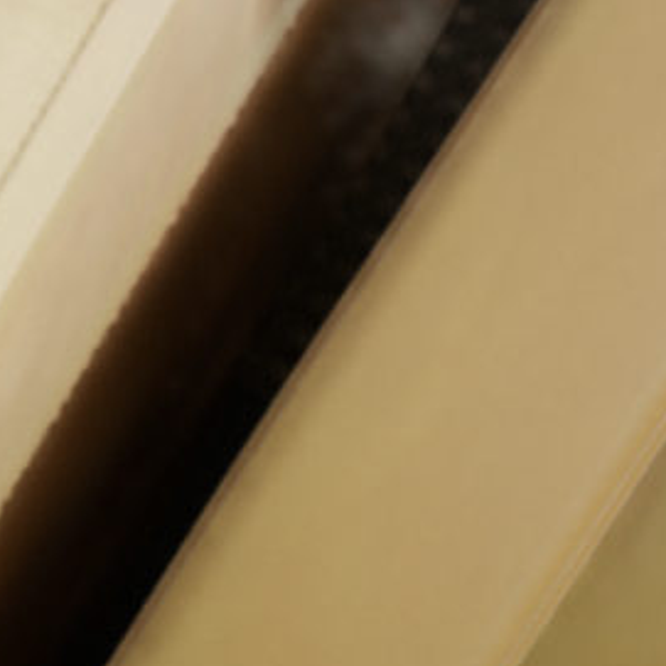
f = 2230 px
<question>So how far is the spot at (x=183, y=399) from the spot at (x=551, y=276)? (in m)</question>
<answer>The real-world distance between the spot at (x=183, y=399) and the spot at (x=551, y=276) is approximately 0.474m.</answer>
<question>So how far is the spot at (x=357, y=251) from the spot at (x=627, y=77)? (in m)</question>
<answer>The real-world distance between the spot at (x=357, y=251) and the spot at (x=627, y=77) is approximately 0.717m.</answer>
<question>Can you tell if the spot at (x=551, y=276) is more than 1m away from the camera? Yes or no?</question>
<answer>No</answer>
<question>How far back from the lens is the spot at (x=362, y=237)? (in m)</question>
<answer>Seen from the camera, the spot at (x=362, y=237) lies at a depth of 1.407m.</answer>
